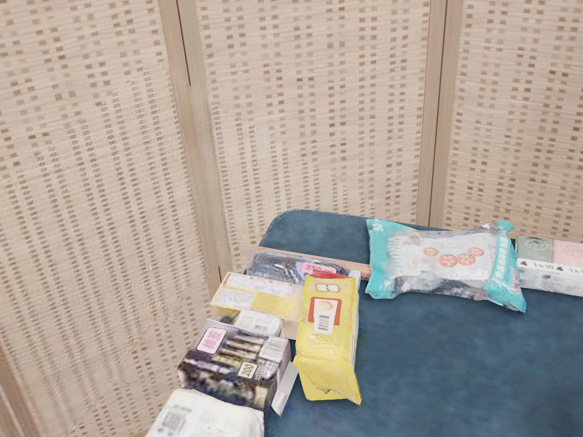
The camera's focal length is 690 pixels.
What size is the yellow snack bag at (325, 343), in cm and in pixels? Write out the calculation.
Physical size: about 18.0 cm
Endpoints: (324, 271), (327, 399)
Size in pixels = sqrt((327 - 324)^2 + (399 - 271)^2) = 128 px
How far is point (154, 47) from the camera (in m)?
1.213
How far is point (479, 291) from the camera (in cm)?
101.4
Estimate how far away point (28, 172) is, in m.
1.233
